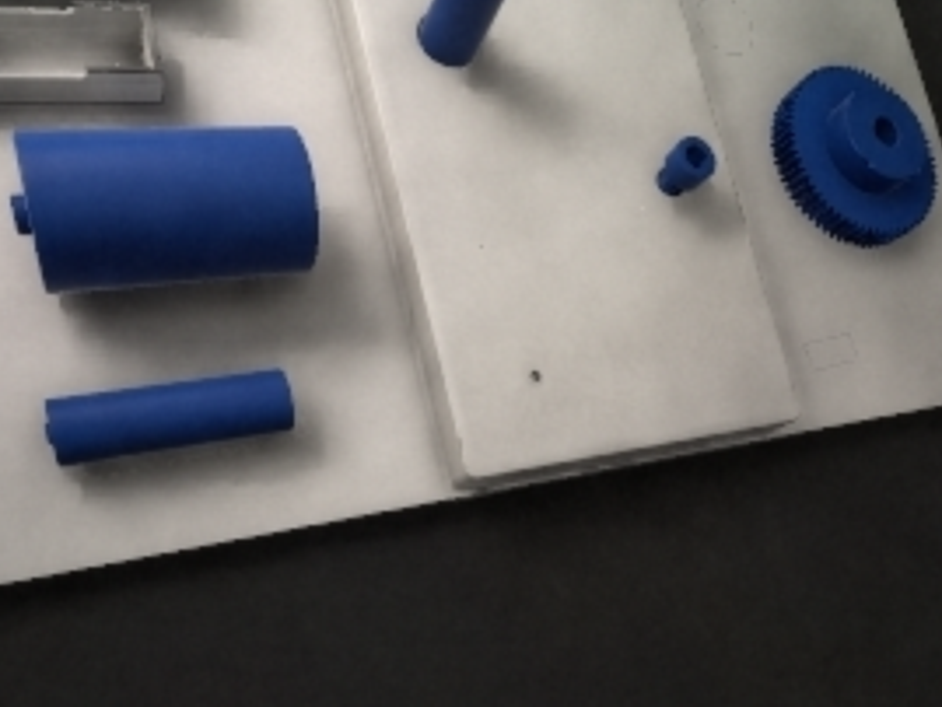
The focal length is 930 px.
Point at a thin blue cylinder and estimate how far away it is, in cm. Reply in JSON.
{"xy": [85, 428], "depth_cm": 19.3}
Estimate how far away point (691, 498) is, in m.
0.274
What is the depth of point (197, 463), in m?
0.215
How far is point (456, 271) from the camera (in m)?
0.237
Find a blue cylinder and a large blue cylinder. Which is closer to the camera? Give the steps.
Blue cylinder: pixel (460, 15), depth ≈ 23.1 cm
Large blue cylinder: pixel (71, 208), depth ≈ 18.5 cm
Depths: 18.5 < 23.1
Closer to the camera: large blue cylinder
